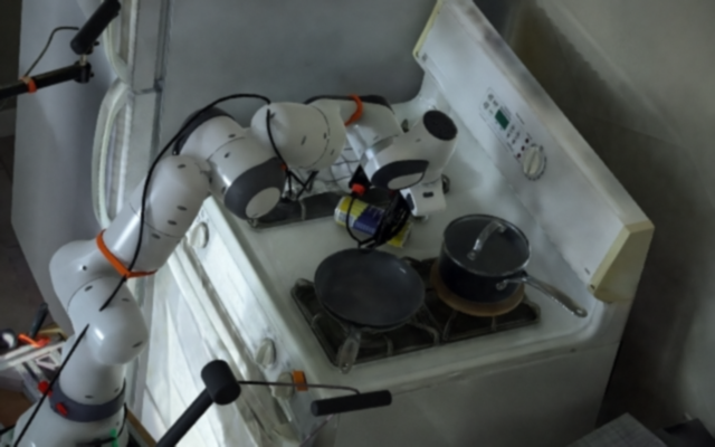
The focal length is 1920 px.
**i need the depth for the burner grate @ (296, 302)
(Unit: feet) Tell me briefly.**
11.8 ft.

**What's the depth to the black saucepan @ (457, 284)? (Unit: feet) Tell me briefly.**
I'd say 11.7 ft.

**I'd like the distance from the camera to the spot at (344, 110). (Unit: feet) Tell me briefly.**
About 11.2 ft.

**From the camera's viewpoint, is the spot at (41, 7) closer in than the glass saucepan lid @ (480, 250)? (Y/N)**
N

**For this image, determine the depth of the dark grey frying pan @ (361, 288). (Unit: feet) Tell me briefly.**
It's about 11.8 ft away.

